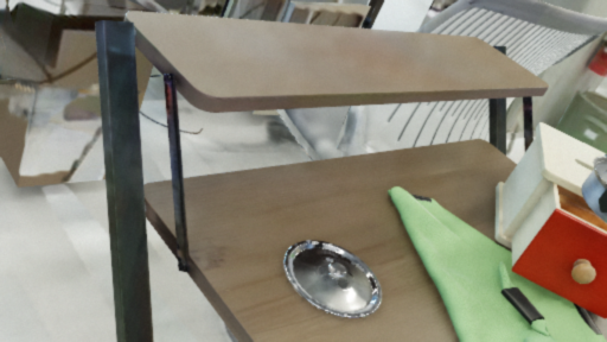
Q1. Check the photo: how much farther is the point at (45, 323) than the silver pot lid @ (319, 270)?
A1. 27.4 in

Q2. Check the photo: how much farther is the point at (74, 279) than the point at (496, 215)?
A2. 22.9 in

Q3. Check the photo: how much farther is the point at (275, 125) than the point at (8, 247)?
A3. 36.0 in

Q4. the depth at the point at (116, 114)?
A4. 22.5 in

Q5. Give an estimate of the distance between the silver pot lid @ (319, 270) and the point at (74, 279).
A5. 38.1 in

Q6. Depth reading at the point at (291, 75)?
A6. 24.7 in

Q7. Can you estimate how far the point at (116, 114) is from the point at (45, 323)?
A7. 34.7 in

